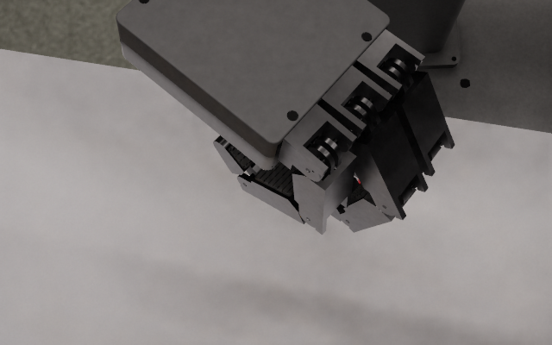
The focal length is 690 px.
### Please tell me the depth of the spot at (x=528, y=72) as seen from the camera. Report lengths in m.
Roughly 0.901 m.

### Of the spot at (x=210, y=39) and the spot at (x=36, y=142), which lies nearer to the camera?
The spot at (x=210, y=39).

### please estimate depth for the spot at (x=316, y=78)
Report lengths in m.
Roughly 0.329 m.

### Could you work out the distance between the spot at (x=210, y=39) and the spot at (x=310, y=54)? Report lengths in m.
Roughly 0.049 m.

